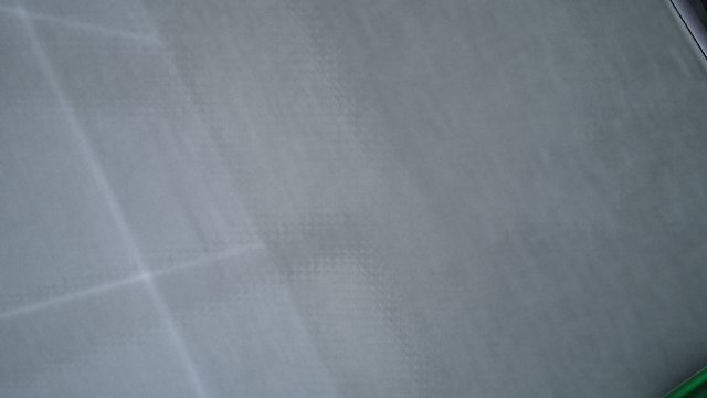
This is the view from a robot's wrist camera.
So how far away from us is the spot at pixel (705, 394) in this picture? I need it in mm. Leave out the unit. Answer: 172
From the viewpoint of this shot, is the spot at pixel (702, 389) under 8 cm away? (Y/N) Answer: N
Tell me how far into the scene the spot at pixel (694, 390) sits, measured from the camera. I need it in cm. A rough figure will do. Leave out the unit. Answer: 17
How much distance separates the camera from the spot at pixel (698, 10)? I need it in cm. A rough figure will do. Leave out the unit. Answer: 60
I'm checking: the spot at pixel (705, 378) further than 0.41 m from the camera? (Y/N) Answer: N
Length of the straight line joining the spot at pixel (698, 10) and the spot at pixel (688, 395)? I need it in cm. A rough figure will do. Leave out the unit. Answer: 51
